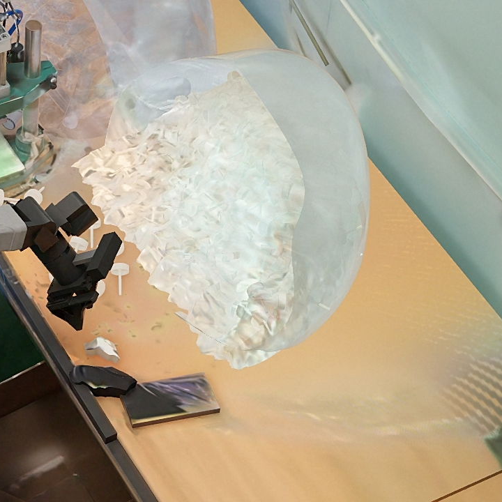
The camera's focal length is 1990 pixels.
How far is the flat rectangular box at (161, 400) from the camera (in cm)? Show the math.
Actual size ≈ 16.0 cm
Edge pixels: (124, 407), (212, 391)
Size in the image = √((212 - 124)² + (407 - 391)²) = 89 px
Depth = focal length × actual size / size in the image = 1990 × 16.0 / 89 = 357.8 cm
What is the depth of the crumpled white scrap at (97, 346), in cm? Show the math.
Actual size ≈ 6.4 cm
Edge pixels: (83, 343), (117, 352)
Size in the image = √((117 - 83)² + (352 - 343)²) = 35 px
Depth = focal length × actual size / size in the image = 1990 × 6.4 / 35 = 363.9 cm
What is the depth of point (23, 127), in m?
3.77
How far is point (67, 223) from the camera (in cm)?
333.5
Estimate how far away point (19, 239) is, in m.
3.27
